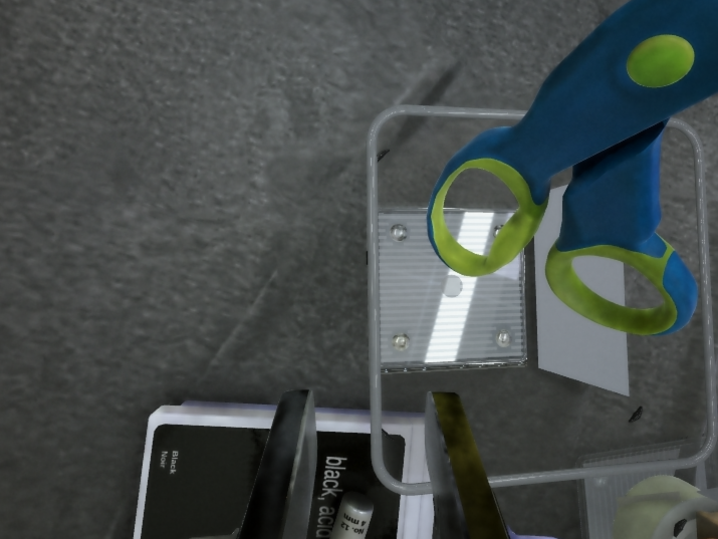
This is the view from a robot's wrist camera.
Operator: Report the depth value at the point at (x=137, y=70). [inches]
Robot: about 6.3 inches
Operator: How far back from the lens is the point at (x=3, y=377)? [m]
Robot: about 0.151 meters
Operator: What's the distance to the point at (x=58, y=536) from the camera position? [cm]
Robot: about 15.3 centimeters
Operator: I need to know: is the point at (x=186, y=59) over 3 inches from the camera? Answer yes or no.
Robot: yes
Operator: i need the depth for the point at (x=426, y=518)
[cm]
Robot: about 15.7 centimeters
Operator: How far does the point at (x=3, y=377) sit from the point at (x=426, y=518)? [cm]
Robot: about 18.7 centimeters
